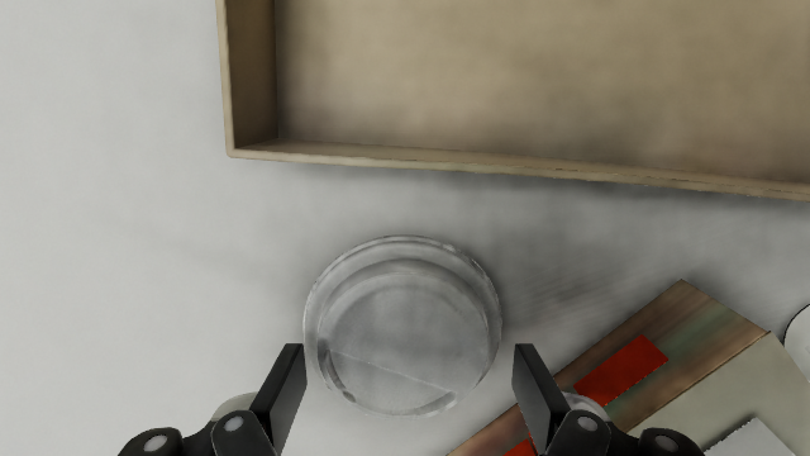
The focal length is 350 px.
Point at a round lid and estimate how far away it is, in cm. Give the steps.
Position in the image: (403, 337)
Edge pixels: (334, 393), (470, 257)
Size in the image = sqrt((470 - 334)^2 + (393 - 257)^2) = 192 px
Real size: about 8.4 cm
Depth = focal length * real size / size in the image = 350 * 8.4 / 192 = 15.3 cm
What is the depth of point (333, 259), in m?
0.157
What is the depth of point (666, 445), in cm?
9.3
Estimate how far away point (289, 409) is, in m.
0.125
